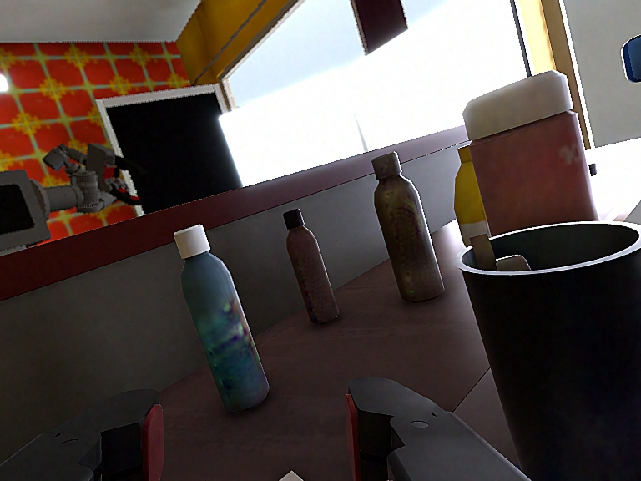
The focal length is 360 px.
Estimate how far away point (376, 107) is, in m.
0.701
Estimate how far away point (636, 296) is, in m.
0.112
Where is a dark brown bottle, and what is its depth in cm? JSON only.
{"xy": [400, 200], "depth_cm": 41.1}
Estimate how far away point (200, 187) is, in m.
0.477
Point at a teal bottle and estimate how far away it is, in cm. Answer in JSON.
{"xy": [243, 371], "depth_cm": 31.7}
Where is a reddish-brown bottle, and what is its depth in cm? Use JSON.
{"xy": [320, 292], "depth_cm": 45.4}
